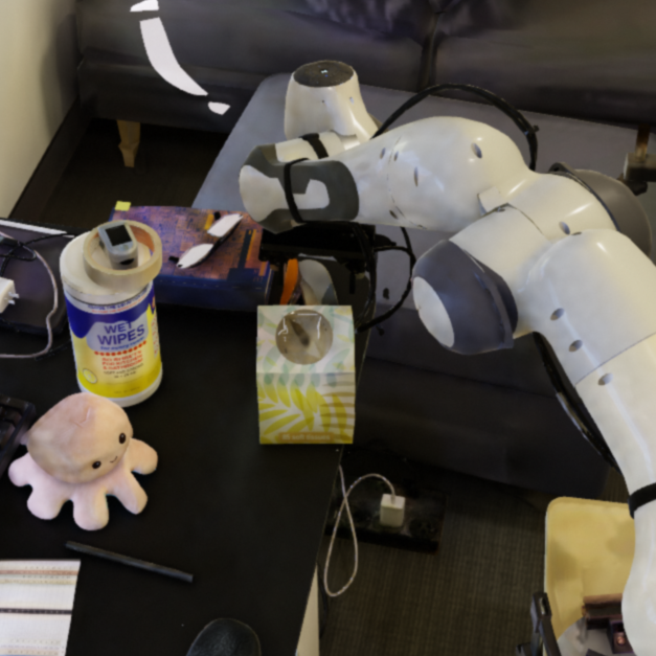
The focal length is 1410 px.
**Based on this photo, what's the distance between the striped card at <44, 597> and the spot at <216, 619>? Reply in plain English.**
Best guess: 0.7ft.

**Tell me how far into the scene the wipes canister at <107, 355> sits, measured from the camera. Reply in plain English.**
I'd estimate 5.5ft.

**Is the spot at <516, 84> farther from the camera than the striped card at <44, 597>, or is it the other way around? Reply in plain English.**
My answer is the spot at <516, 84>.

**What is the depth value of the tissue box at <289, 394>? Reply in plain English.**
The depth is 5.4ft.

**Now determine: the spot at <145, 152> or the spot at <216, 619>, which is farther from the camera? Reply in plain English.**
The spot at <145, 152> is further.

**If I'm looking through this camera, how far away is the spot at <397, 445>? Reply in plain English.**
The spot at <397, 445> sits about 8.4ft away.

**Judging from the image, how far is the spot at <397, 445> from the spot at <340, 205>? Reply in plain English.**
Looks like 4.0ft.

